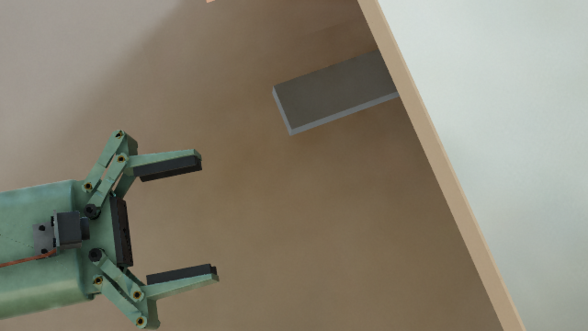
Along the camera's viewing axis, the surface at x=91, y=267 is 635 mm out.
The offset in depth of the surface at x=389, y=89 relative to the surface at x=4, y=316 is 563 mm.
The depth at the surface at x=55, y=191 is 645 mm.
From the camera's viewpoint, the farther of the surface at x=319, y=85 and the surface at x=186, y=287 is the surface at x=319, y=85.
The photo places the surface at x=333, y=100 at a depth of 1193 mm.
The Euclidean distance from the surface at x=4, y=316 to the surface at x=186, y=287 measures 145 mm.
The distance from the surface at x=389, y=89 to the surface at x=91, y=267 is 666 mm.
